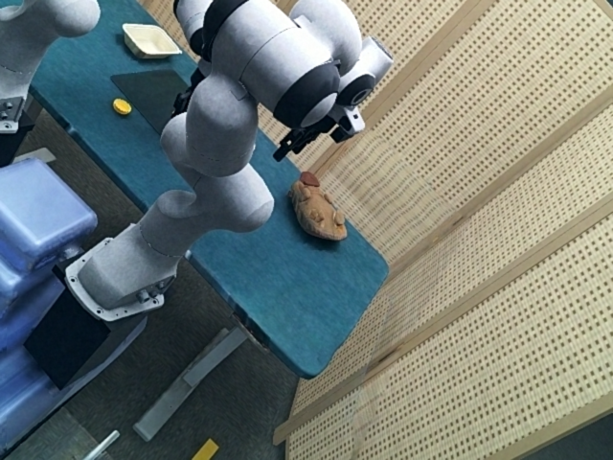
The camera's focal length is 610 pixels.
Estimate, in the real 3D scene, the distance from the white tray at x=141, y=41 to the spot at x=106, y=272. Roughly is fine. ~3 ft.
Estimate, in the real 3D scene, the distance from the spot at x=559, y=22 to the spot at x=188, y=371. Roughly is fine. ~5 ft.
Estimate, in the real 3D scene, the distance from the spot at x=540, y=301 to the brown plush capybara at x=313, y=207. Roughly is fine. ~2 ft.
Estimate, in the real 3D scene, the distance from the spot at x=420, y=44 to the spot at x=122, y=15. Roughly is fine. ~3 ft.
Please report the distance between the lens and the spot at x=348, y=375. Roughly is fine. ~7 ft.
